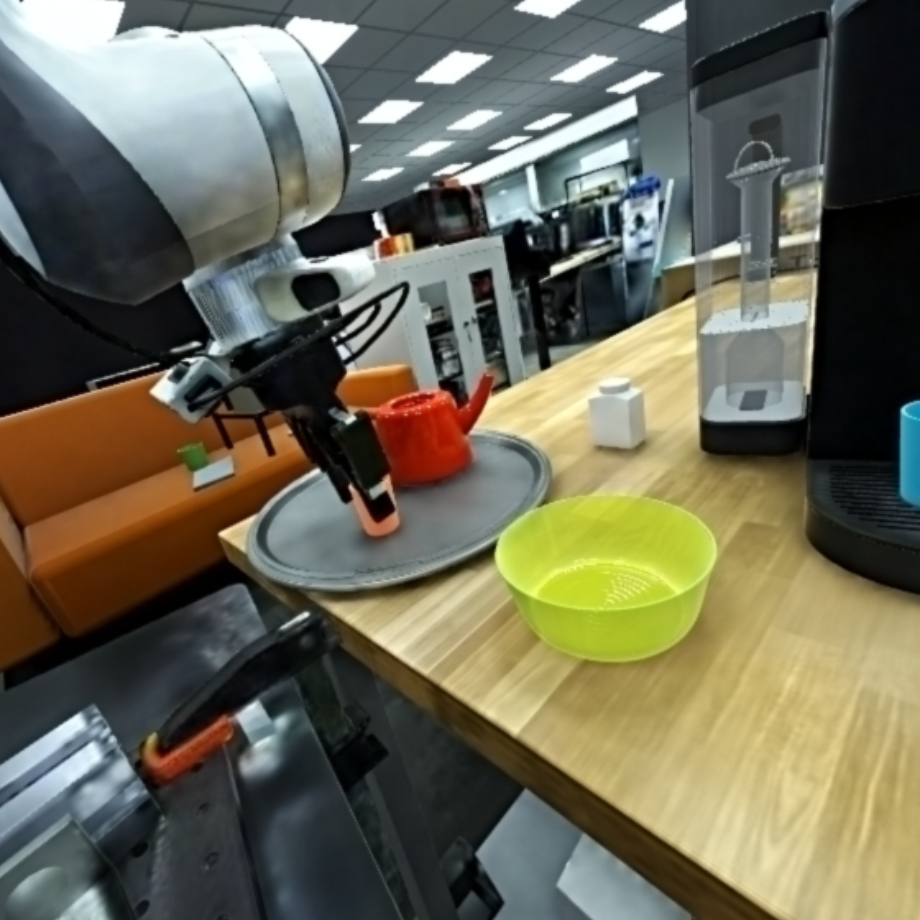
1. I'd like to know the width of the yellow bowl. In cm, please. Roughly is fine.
~11 cm
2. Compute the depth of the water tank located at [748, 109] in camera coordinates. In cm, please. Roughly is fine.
~33 cm
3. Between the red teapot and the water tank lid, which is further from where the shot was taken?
The red teapot
